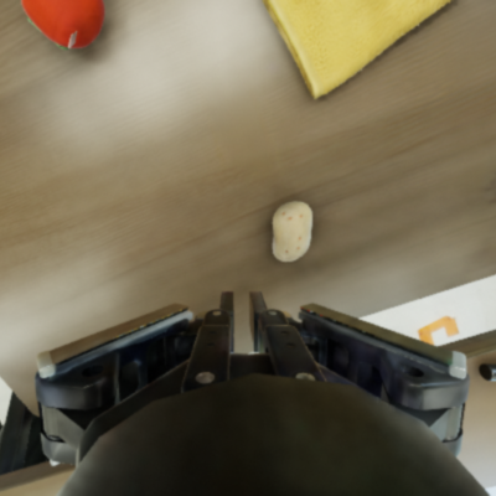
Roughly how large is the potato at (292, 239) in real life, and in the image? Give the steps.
Physical size: about 5.6 cm
Edges: (292, 202), (292, 261)
Size in pixels = 261 - 202 = 59 px
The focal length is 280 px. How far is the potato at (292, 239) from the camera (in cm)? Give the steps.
Distance from the camera = focal length * physical size / size in pixels = 280 * 5.6 / 59 = 26.6 cm
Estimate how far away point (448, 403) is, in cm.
7.9
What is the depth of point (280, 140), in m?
0.255
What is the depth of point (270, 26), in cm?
22.5
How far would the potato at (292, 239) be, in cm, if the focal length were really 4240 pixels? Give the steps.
Distance from the camera = focal length * physical size / size in pixels = 4240 * 5.6 / 59 = 402.4 cm
